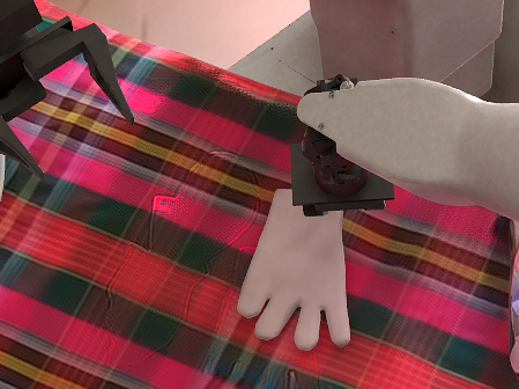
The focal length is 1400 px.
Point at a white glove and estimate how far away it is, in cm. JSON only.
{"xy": [286, 274], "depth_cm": 148.3}
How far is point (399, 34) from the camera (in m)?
1.539
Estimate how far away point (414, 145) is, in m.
1.188
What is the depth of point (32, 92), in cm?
123.8
